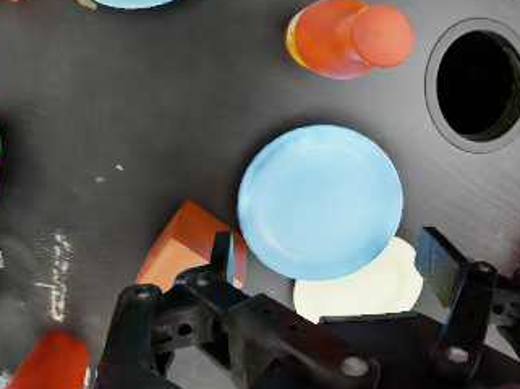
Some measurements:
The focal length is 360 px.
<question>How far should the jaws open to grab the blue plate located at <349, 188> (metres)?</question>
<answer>0.098 metres.</answer>
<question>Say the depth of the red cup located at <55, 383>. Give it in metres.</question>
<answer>0.225 metres.</answer>
